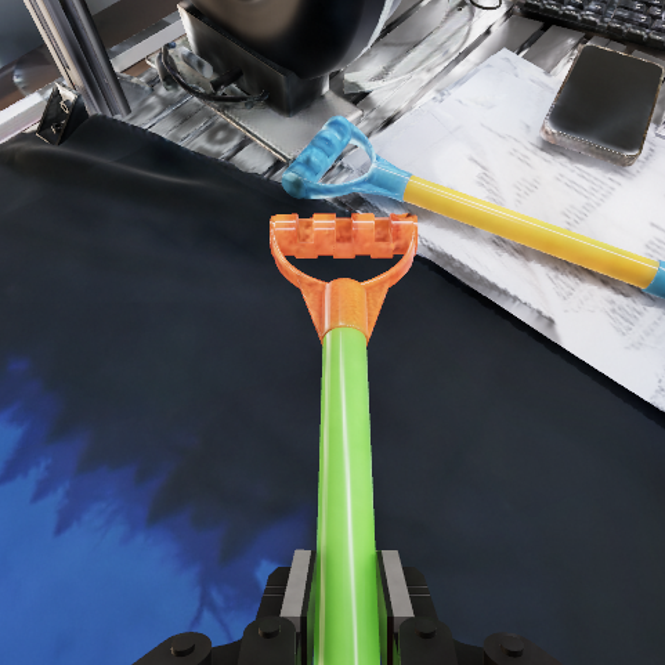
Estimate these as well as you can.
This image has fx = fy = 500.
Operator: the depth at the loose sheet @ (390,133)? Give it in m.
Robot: ~0.423 meters
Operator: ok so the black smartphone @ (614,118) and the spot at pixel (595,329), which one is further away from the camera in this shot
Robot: the black smartphone @ (614,118)
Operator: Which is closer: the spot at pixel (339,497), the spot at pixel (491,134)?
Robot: the spot at pixel (339,497)
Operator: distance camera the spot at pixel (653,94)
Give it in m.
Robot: ~0.422 meters
